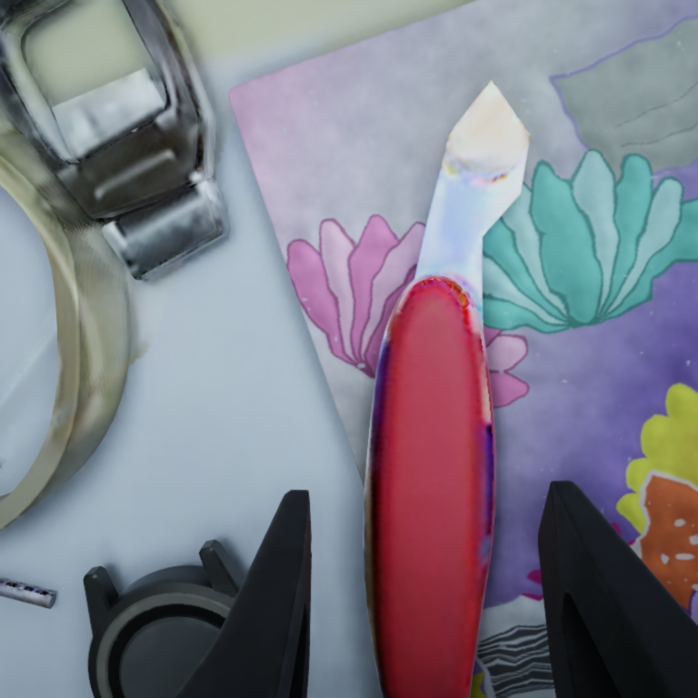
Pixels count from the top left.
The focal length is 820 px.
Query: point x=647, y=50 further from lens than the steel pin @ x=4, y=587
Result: no
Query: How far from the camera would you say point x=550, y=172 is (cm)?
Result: about 13.4 centimeters
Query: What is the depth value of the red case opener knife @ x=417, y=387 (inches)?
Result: about 5.2 inches
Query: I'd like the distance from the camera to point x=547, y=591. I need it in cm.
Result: about 11.8 centimeters
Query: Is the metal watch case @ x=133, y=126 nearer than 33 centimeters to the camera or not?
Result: yes
